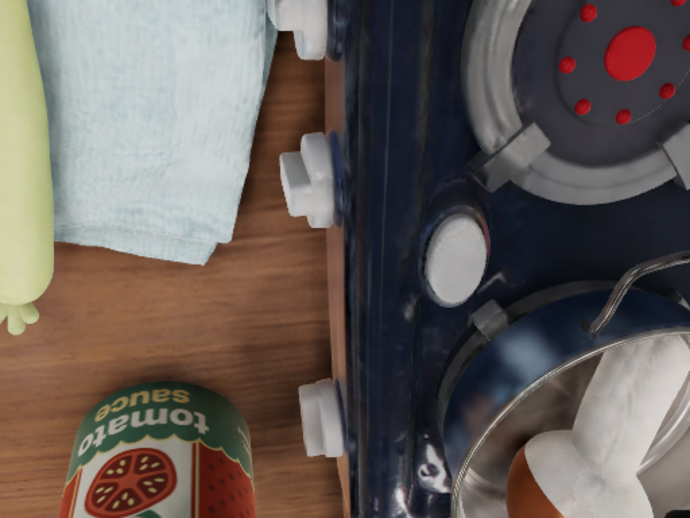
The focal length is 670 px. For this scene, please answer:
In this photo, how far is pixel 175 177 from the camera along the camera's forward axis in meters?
0.193

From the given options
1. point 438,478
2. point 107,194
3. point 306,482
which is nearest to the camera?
point 107,194

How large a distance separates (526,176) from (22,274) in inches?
5.31

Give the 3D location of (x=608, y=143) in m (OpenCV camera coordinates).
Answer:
(0.069, -0.030, 0.175)

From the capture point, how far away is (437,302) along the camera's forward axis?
0.192m

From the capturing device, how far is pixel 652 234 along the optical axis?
0.650ft

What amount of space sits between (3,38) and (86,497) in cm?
13.2

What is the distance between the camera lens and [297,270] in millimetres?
231

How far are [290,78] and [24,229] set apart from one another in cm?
8.4

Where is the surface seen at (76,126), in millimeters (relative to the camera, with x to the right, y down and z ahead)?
(-70, -35, 174)

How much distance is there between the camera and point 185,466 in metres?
0.210

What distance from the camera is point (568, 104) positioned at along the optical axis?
0.545ft

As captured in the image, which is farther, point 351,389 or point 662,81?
point 351,389

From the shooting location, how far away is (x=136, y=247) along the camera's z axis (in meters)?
0.207

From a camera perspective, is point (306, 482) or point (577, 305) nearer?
point (577, 305)

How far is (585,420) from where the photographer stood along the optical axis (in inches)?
7.56

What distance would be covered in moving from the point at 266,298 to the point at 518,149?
106mm

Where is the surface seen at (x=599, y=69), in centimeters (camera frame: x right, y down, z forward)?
(6.2, -4.6, 16.3)

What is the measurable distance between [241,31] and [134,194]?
2.22 inches

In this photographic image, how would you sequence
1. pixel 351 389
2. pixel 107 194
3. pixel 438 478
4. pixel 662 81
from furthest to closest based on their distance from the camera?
pixel 438 478
pixel 351 389
pixel 107 194
pixel 662 81

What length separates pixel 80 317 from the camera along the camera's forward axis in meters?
0.225

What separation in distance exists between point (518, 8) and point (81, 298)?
160mm
